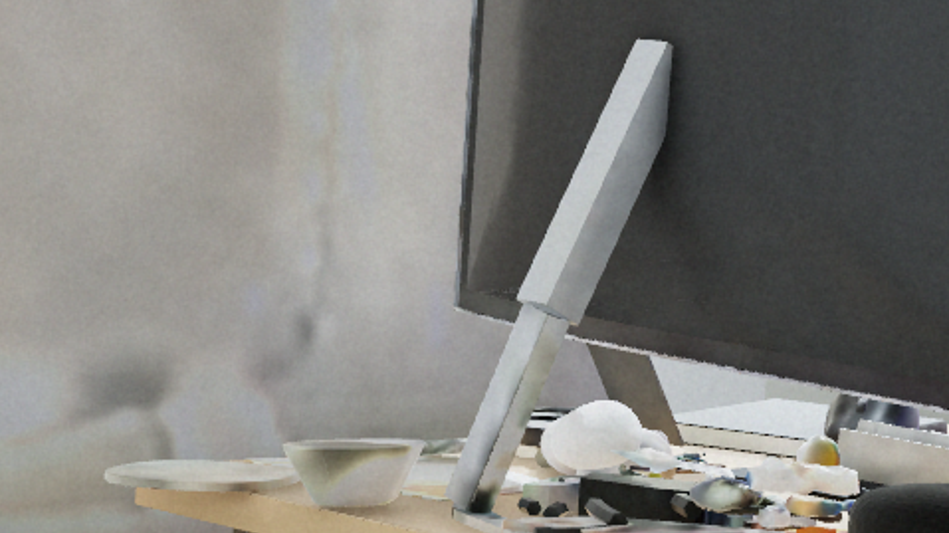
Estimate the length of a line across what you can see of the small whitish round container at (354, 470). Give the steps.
True span ≈ 4.0 cm
Endpoints: (354, 440), (354, 507)
Apparent span = 507 - 440 = 67 px
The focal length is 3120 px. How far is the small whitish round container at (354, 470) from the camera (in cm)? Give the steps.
Depth = focal length · true span / apparent span = 3120 · 4.0 / 67 = 186.3 cm
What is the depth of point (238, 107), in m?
2.165
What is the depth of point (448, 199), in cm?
231.3
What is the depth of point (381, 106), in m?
2.257
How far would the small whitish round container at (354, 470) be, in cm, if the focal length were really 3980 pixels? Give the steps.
Depth = focal length · true span / apparent span = 3980 · 4.0 / 67 = 237.6 cm
